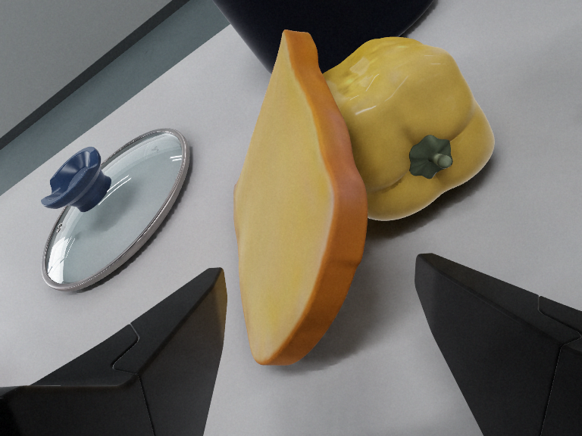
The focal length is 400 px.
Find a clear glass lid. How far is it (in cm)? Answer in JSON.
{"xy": [144, 168], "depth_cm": 33.2}
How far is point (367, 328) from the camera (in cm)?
17.1
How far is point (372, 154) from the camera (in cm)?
15.3
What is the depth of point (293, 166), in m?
0.15
